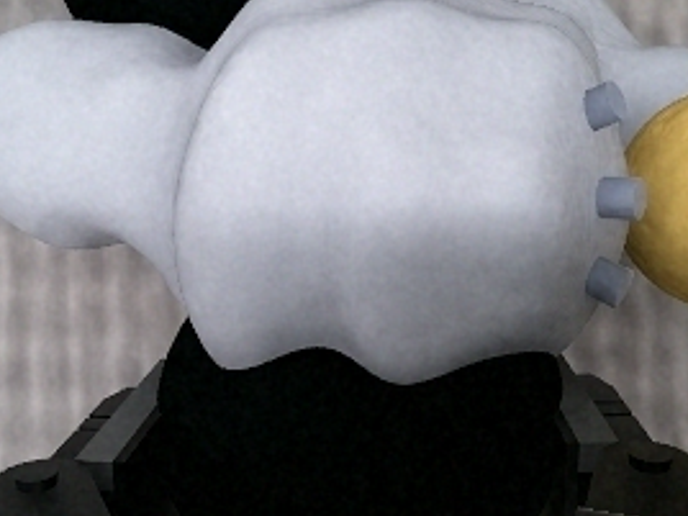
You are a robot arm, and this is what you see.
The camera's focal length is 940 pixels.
3D dist the surface at (299, 283) to the surface at (548, 240) (cm): 2.9
depth at the surface at (391, 240) (cm): 10.3
the surface at (301, 358) depth (from camera) (cm): 11.6
the surface at (101, 178) distance to camera (cm): 12.7
farthest of the surface at (299, 283) and the surface at (145, 394): surface at (145, 394)
the surface at (211, 142) distance from viewpoint (cm): 10.7
lens-to-surface at (548, 240) distance (cm): 11.0
